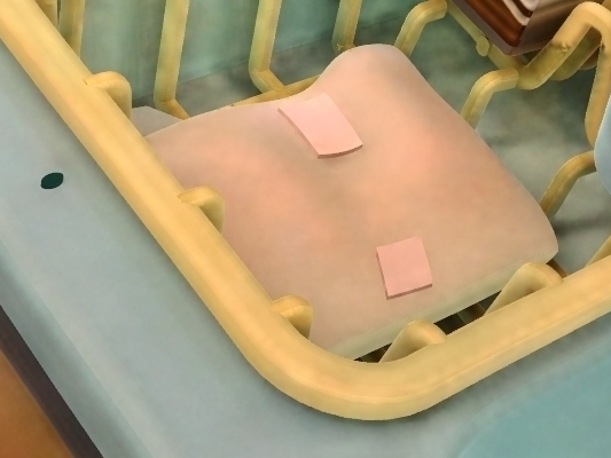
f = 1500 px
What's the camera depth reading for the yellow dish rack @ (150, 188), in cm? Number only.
24.1
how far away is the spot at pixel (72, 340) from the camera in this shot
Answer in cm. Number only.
22.9
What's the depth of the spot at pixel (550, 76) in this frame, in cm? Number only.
34.8
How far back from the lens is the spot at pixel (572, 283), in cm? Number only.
24.6
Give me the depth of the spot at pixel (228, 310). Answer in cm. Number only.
23.0
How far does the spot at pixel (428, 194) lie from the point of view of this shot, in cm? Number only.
30.6
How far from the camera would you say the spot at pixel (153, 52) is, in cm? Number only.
33.4
